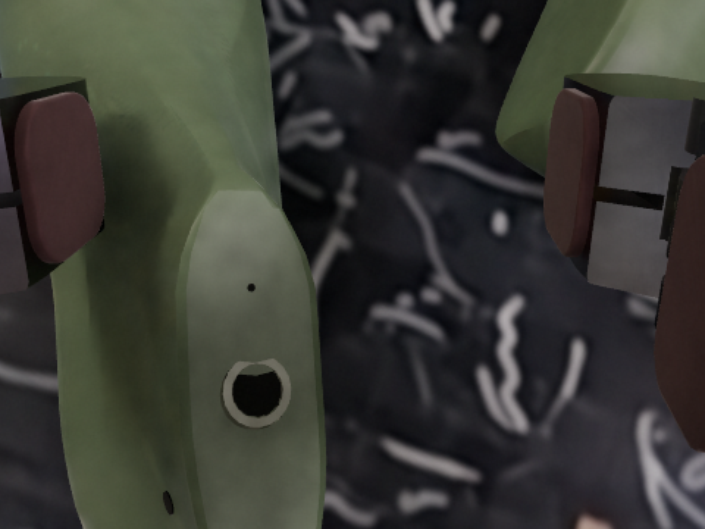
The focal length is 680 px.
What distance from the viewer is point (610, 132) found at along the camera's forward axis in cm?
11.4

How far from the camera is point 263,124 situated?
0.677 feet

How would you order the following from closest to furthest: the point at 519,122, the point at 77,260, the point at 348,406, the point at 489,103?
the point at 77,260, the point at 519,122, the point at 348,406, the point at 489,103

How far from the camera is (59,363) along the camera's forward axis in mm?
181

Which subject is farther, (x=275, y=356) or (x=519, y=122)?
(x=519, y=122)

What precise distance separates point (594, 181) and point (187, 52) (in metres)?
0.111

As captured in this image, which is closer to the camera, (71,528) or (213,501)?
(213,501)

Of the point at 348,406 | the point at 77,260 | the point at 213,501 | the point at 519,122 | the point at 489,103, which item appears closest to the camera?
the point at 213,501

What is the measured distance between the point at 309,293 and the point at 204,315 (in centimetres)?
2.2

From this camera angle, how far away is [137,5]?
18.5 centimetres

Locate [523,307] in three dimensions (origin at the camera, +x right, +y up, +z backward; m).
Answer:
(0.058, -0.015, -0.233)

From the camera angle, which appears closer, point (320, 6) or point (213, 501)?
point (213, 501)

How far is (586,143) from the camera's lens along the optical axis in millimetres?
118

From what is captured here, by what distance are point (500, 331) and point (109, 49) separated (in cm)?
14.8

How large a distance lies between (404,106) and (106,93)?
115 mm

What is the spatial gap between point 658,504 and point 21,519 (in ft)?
0.667

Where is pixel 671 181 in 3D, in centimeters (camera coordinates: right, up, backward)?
(5.1, 1.3, -11.1)

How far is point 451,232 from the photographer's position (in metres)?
0.239

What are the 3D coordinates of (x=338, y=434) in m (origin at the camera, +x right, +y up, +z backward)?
(-0.005, -0.055, -0.223)

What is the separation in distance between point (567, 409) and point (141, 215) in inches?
5.96

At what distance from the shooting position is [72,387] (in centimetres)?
17.3

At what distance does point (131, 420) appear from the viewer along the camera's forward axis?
0.495 feet

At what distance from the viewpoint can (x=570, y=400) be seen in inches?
8.94
